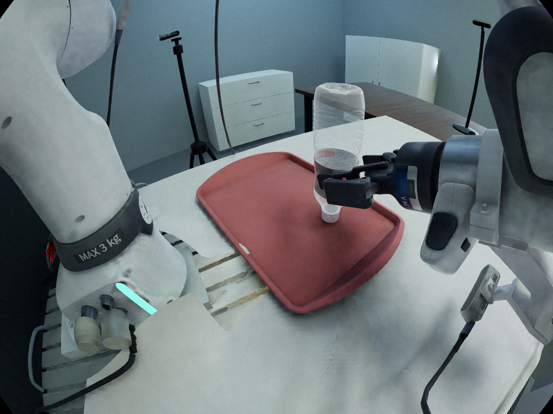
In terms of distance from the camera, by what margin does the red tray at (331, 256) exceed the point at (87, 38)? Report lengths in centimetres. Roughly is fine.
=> 22 cm
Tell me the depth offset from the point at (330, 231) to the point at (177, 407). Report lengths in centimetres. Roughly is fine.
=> -20 cm
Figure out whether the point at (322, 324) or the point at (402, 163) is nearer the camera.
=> the point at (402, 163)
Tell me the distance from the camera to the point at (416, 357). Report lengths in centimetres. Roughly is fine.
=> 20 cm
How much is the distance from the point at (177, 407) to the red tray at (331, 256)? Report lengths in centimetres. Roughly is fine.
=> 30 cm
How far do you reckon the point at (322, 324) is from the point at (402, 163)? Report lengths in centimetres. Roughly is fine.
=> 21 cm
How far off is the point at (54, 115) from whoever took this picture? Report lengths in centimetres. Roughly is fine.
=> 10 cm
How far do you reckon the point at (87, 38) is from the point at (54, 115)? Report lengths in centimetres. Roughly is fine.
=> 9 cm
